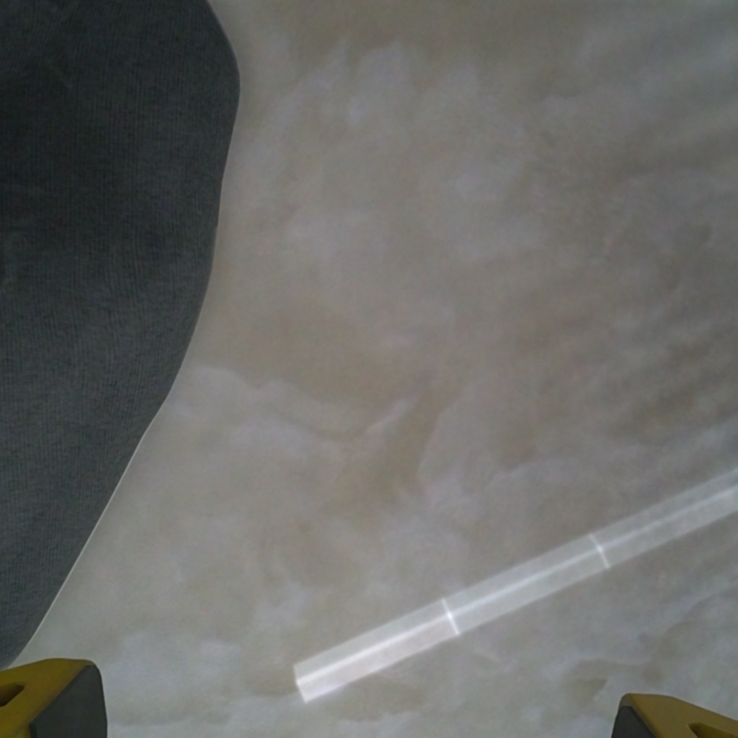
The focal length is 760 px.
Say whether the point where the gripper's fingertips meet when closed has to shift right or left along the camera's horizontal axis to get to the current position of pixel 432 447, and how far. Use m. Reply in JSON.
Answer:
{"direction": "right", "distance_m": 0.019}

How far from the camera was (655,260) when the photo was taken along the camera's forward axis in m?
0.205

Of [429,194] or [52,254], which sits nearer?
[52,254]

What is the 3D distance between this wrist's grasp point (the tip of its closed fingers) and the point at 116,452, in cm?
9.0

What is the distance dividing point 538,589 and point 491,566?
0.017 m

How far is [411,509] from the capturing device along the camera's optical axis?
21.3 centimetres

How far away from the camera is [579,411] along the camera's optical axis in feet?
0.697

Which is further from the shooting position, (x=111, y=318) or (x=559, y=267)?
(x=559, y=267)

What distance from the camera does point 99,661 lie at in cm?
21.3

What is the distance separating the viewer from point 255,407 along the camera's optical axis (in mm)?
202

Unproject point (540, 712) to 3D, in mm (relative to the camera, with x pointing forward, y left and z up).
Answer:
(233, -53, -105)

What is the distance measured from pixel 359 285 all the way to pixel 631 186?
0.076 meters

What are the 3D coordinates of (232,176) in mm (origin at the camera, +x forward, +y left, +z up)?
(188, 34, 48)

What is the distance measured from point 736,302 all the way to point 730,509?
62mm

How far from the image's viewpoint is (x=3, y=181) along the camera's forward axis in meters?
0.138

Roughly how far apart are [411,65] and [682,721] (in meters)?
0.156

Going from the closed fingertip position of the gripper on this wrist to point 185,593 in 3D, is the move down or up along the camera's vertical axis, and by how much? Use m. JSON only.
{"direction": "down", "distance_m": 0.021}

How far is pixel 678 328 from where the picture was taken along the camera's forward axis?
21.0 centimetres

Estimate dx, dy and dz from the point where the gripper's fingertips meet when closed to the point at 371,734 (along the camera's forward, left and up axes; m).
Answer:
(0.136, -0.003, -0.068)

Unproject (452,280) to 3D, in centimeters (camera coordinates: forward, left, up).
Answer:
(20.0, -2.2, 2.3)

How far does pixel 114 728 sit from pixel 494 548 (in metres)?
0.121

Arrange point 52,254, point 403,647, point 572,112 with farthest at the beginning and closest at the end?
point 403,647, point 572,112, point 52,254

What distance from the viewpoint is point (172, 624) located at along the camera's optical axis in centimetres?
21.3

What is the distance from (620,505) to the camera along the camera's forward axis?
22.0cm

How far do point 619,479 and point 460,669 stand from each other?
0.074 m

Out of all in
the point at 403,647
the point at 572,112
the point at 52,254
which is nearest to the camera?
the point at 52,254

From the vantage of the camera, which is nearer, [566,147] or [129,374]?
[129,374]
